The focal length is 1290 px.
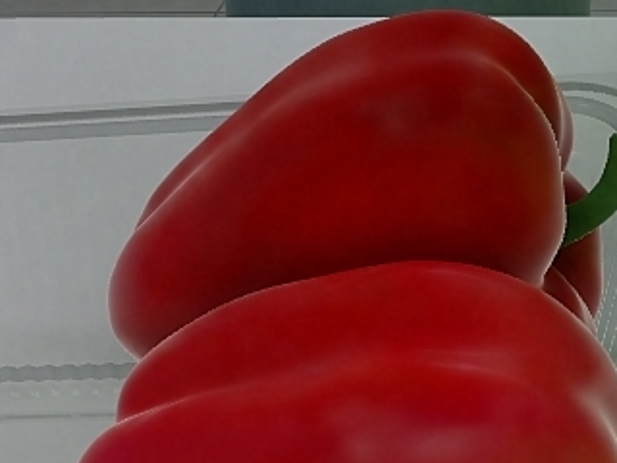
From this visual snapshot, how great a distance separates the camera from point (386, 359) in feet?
0.524

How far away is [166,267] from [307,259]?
0.099 ft

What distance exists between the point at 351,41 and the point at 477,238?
52 millimetres

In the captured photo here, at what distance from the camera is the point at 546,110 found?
0.748 feet

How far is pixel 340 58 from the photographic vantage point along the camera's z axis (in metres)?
0.228

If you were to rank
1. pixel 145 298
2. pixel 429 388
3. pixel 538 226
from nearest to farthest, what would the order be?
pixel 429 388
pixel 538 226
pixel 145 298

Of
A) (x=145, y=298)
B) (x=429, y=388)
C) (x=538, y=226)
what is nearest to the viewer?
(x=429, y=388)

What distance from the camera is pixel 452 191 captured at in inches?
7.81

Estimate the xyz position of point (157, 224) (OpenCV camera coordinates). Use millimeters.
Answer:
(-27, -1, 230)

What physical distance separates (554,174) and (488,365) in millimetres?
59

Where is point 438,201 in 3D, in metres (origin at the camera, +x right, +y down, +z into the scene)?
(0.020, -0.005, 0.198)

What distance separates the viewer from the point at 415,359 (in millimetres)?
159

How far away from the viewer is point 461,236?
0.199 m

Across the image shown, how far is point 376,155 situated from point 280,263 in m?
0.023

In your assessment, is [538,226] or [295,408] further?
[538,226]

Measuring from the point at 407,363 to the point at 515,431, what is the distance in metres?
0.016

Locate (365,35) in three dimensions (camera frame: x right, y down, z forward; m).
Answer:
(0.010, -0.035, 0.233)

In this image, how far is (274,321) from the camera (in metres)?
0.177

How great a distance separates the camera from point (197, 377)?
17.6 centimetres

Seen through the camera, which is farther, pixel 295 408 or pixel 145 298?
pixel 145 298

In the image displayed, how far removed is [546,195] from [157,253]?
0.067 metres

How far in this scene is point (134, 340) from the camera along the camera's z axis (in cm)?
23.3
